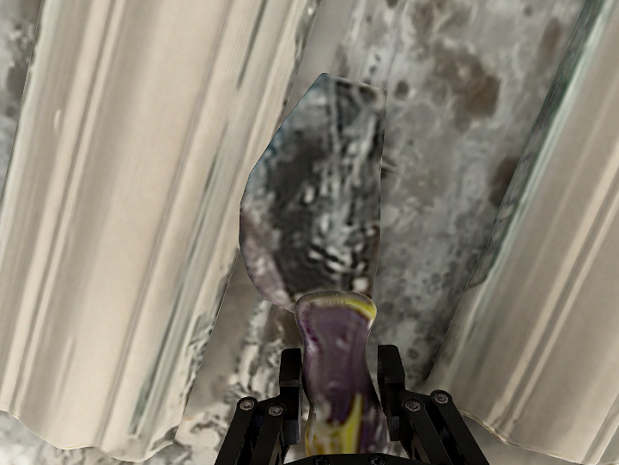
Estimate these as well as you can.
Query: Can you tell how far the purple handled scraper located at (312, 186) is from the camera?
1: 73 millimeters
2: 340 millimeters
3: 158 millimeters
4: 731 millimeters
Result: 3
Query: What is the direct line distance between the surface at (575, 246) and the purple handled scraper located at (312, 186)?
1: 233 millimeters
2: 122 millimeters
3: 445 millimeters
Result: 2
Query: What's the camera depth reading for the surface at (489, 398)?
1: 206 millimeters
2: 74 millimeters
3: 123 millimeters
Result: 1
Query: What's the camera depth reading for the surface at (351, 202)?
1: 157 millimeters
2: 72 millimeters
3: 340 millimeters
4: 737 millimeters
Result: 1
Query: How far does the camera sit from the surface at (18, 403)?
1: 112 millimeters
2: 59 millimeters
3: 213 millimeters
4: 31 millimeters
Result: 3
Query: Which of the two, the surface at (362, 421) or the surface at (26, 227), is further from the camera?
1: the surface at (362, 421)
2: the surface at (26, 227)
Result: 2
Query: Measure the straight-line distance from the surface at (351, 202) to the surface at (18, 403).
1: 192 millimeters
2: 91 millimeters
Result: 1
